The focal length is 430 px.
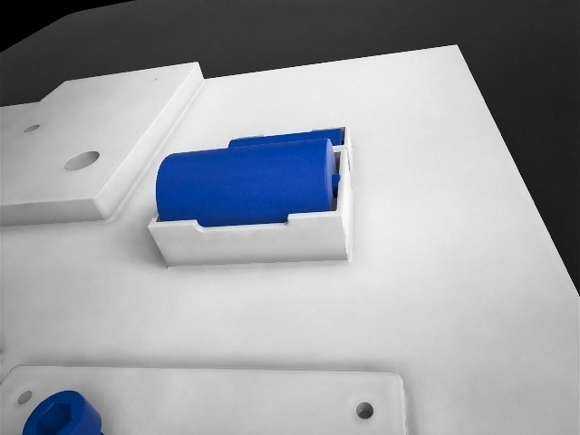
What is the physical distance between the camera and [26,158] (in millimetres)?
219

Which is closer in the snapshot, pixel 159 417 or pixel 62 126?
pixel 159 417

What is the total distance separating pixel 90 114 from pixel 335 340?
20.7 centimetres

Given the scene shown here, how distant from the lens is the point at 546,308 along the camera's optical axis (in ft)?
0.377

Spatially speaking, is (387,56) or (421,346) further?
(387,56)

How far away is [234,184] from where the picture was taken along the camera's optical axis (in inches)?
5.39

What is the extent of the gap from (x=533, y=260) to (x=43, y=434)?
0.134m

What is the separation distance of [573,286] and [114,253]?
0.156 meters

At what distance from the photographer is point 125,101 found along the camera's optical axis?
255 millimetres

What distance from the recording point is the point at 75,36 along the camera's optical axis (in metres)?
0.512

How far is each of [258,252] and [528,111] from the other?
15.0 centimetres

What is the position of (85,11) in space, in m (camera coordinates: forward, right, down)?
(0.633, -0.304, -0.306)

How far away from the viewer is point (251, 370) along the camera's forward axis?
0.355 ft

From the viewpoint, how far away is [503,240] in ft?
0.447

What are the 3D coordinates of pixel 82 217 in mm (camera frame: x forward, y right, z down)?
(185, -90, 0)

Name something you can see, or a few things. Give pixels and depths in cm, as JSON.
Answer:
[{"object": "thick blue cylinder", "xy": [286, 172], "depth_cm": 13.4}]

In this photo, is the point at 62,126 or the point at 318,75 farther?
the point at 318,75

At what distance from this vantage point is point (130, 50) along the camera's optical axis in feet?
1.374
